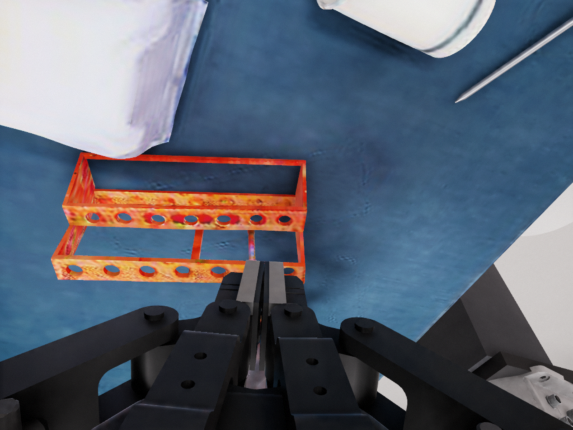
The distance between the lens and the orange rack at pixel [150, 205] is 12.7 inches.
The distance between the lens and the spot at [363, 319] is 4.4 inches.
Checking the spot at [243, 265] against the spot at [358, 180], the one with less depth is the spot at [243, 265].
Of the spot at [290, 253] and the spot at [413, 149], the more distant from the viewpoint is the spot at [290, 253].
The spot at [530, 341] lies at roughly 26.2 inches from the camera.
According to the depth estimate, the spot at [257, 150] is 14.1 inches from the camera.
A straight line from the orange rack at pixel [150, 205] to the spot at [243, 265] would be 3.3 inches long.
